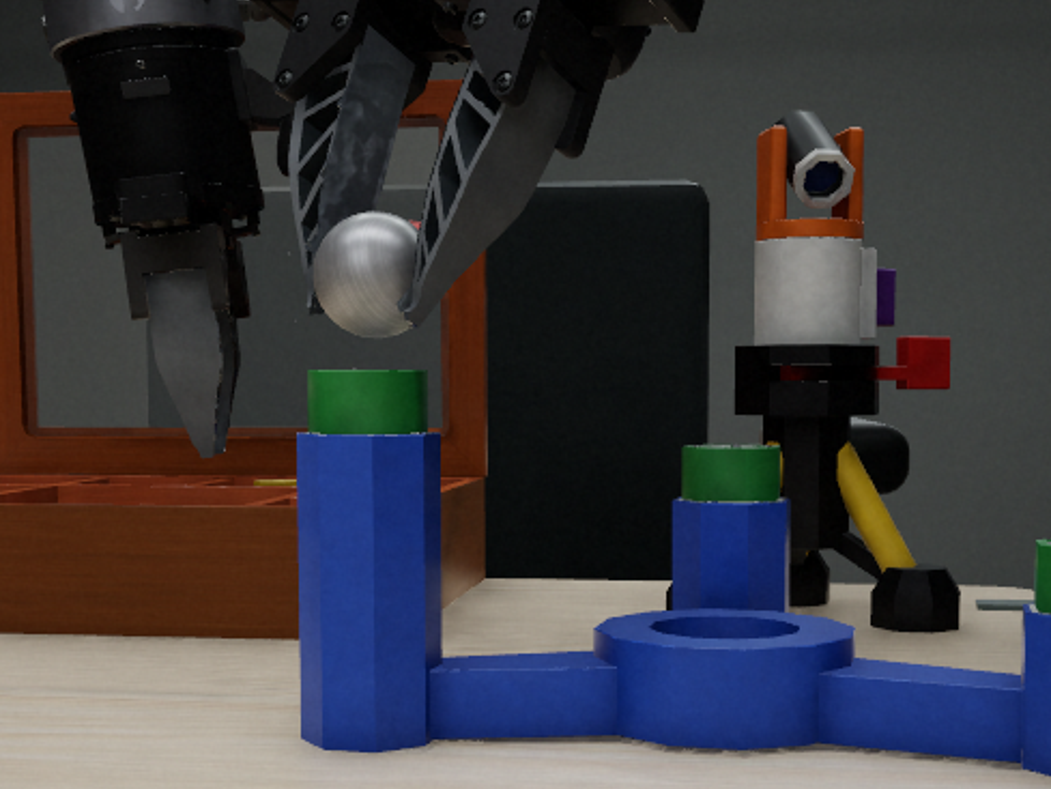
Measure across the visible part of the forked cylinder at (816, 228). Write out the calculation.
Real span ≈ 4.3 cm
Edges: (756, 228), (863, 228)
Span in the image = 863 - 756 = 107 px
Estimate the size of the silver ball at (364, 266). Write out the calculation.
Real span ≈ 3.2 cm
Edges: (359, 335), (369, 213)
Span in the image = sqrt((369 - 359)^2 + (335 - 213)^2) = 122 px
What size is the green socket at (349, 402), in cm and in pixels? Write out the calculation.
Real span ≈ 3.2 cm
Edges: (307, 402), (427, 402)
Span in the image = 427 - 307 = 120 px
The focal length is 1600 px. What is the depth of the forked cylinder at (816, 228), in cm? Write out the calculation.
Depth = focal length * real span / span in the image = 1600 * 4.3 / 107 = 64.3 cm
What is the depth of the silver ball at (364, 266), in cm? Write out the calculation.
Depth = focal length * real span / span in the image = 1600 * 3.2 / 122 = 42.0 cm
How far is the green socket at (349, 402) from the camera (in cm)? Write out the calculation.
Depth = focal length * real span / span in the image = 1600 * 3.2 / 120 = 42.7 cm
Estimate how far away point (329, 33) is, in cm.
44.2
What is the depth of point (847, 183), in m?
0.633
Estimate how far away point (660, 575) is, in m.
1.206
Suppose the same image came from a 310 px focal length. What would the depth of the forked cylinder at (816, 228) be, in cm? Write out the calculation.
Depth = focal length * real span / span in the image = 310 * 4.3 / 107 = 12.5 cm
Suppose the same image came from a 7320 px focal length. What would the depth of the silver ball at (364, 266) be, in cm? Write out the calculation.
Depth = focal length * real span / span in the image = 7320 * 3.2 / 122 = 192.0 cm
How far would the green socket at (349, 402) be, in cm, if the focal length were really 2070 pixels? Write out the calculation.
Depth = focal length * real span / span in the image = 2070 * 3.2 / 120 = 55.2 cm
